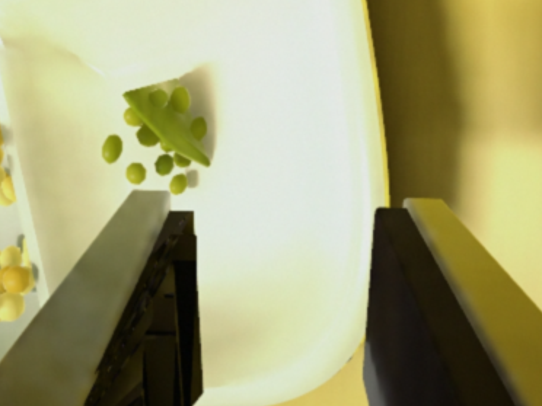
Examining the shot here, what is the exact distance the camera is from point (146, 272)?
0.06 meters

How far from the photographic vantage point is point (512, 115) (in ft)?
0.42

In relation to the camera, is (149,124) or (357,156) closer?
(357,156)

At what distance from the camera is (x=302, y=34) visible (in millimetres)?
141

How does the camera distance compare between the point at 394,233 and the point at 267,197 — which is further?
the point at 267,197

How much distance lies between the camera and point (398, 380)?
66mm

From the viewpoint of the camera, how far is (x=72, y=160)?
171mm

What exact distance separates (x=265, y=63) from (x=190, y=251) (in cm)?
8.4

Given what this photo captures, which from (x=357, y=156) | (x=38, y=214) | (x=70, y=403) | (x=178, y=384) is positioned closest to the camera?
(x=70, y=403)

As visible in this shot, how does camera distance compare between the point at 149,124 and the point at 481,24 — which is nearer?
the point at 481,24

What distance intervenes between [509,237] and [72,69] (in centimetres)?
9.3

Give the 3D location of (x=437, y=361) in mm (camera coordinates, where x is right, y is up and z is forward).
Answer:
(10, -10, 52)

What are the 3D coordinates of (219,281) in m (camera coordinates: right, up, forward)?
(-0.010, -0.015, 0.164)

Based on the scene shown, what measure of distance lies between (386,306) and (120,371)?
0.03 meters

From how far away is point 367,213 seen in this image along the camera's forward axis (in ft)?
0.39

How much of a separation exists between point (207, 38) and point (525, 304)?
10.6cm

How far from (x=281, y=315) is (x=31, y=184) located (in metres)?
0.06

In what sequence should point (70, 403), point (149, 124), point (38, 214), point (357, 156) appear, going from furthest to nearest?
point (38, 214), point (149, 124), point (357, 156), point (70, 403)

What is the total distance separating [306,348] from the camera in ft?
0.43

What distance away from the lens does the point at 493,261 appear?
6.7cm

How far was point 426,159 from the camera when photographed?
13.6 cm

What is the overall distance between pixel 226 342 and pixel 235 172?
0.103 feet

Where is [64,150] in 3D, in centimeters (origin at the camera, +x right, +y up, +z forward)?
(-4.2, 1.1, 17.1)
